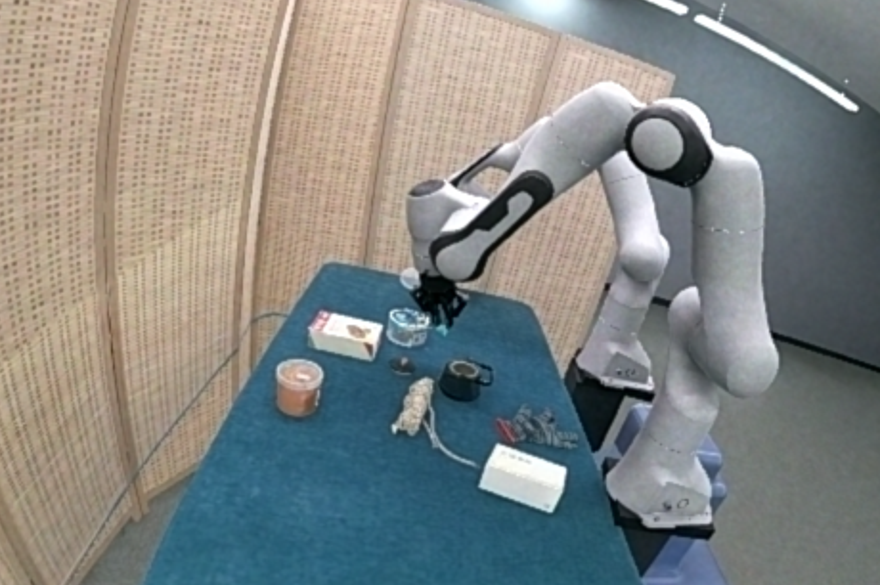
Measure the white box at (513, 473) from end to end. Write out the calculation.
Physical size ≈ 13.3 cm
Edges: (486, 464), (562, 491)
Size in pixels = √((562 − 486)² + (491 − 464)²) = 81 px
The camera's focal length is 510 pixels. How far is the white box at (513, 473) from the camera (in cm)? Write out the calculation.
Distance from the camera = focal length × physical size / size in pixels = 510 × 13.3 / 81 = 83.7 cm
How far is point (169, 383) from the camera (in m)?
1.262
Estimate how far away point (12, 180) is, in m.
0.573
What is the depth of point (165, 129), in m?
0.929
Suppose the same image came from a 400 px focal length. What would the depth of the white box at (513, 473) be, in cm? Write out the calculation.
Distance from the camera = focal length × physical size / size in pixels = 400 × 13.3 / 81 = 65.7 cm
